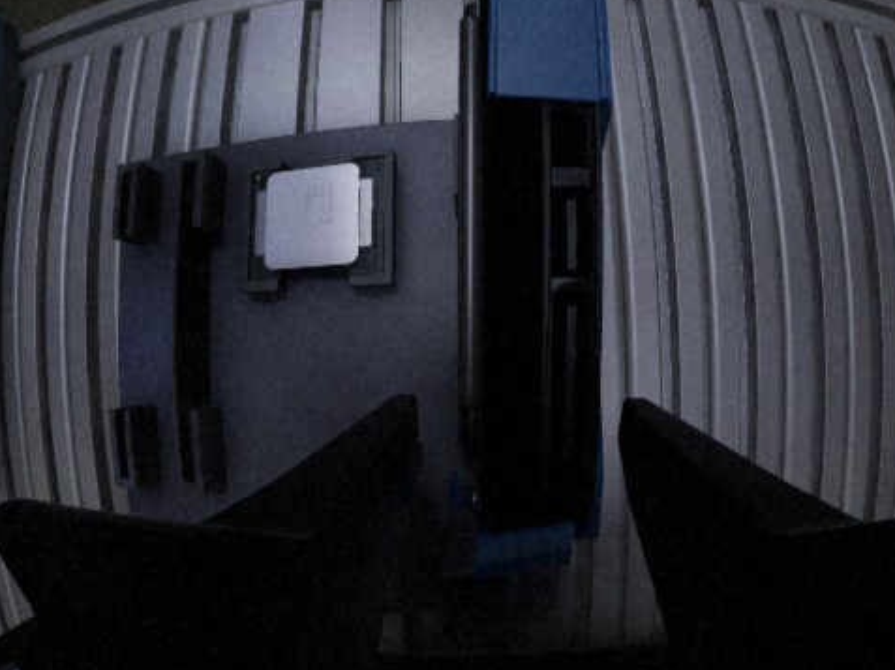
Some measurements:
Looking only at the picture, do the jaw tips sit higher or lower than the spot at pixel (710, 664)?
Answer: higher
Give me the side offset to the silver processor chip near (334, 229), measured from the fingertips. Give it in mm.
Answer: left: 66 mm
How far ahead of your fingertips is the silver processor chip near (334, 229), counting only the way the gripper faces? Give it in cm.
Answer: 12.1 cm
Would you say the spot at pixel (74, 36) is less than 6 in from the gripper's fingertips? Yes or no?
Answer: no
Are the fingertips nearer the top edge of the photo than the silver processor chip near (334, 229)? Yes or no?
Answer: no
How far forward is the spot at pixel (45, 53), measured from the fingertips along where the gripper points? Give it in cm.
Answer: 19.5 cm
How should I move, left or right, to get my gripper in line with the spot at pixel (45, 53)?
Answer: left
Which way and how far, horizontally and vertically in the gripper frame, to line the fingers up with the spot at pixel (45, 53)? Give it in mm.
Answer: left: 274 mm; up: 132 mm
